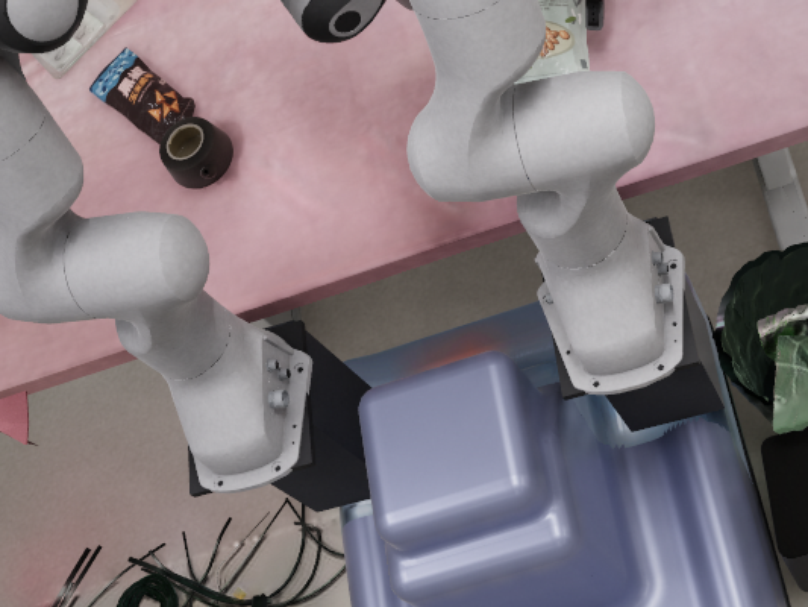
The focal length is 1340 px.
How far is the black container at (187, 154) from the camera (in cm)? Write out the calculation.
True size ≈ 9.9 cm
Opposite edges: (171, 127), (221, 177)
Size in the image = √((221 − 171)² + (177 − 127)²) = 71 px
Distance from the camera = focal length × true size / size in the image = 1340 × 9.9 / 71 = 186.8 cm
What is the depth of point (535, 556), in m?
1.616
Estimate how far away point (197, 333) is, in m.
1.552
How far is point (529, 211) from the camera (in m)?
1.455
